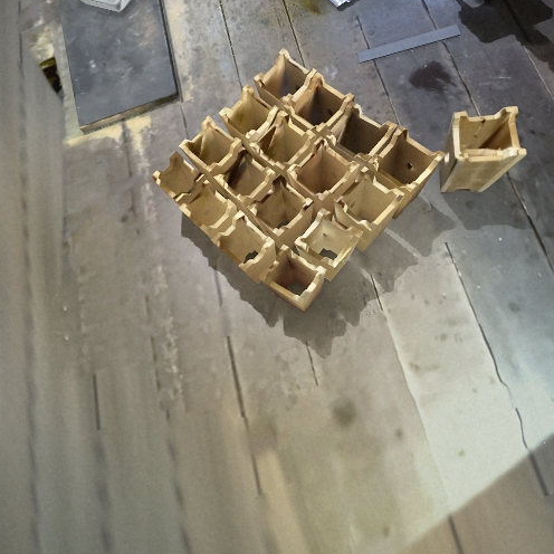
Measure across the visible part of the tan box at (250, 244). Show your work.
Actual size ≈ 7.6 cm
Edges: (234, 262), (262, 232)
Size in the image = √((262 − 234)² + (262 − 232)²) = 41 px
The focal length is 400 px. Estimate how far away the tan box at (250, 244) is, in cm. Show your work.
Distance from the camera = focal length × actual size ÷ size in the image = 400 × 7.6 ÷ 41 = 74.1 cm
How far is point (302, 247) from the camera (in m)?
0.706
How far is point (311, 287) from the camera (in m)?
0.700
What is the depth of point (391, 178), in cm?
72.0
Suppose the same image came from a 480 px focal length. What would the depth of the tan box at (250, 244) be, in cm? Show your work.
Distance from the camera = focal length × actual size ÷ size in the image = 480 × 7.6 ÷ 41 = 89.0 cm
